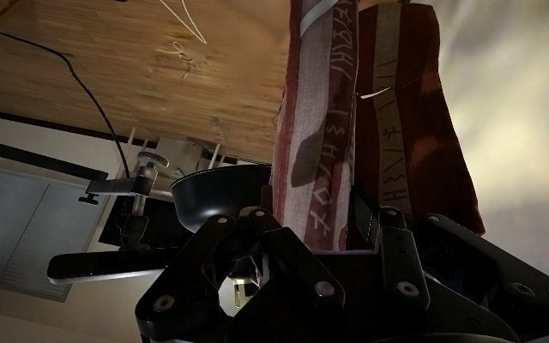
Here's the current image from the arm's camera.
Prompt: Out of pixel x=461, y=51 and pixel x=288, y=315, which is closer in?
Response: pixel x=288, y=315

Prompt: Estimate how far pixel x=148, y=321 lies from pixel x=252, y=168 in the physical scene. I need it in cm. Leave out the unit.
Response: 21.9

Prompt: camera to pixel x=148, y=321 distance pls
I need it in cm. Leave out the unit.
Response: 6.7

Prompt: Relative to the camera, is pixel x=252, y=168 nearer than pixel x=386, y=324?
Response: no

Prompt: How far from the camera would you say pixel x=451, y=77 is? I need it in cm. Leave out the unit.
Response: 61.4

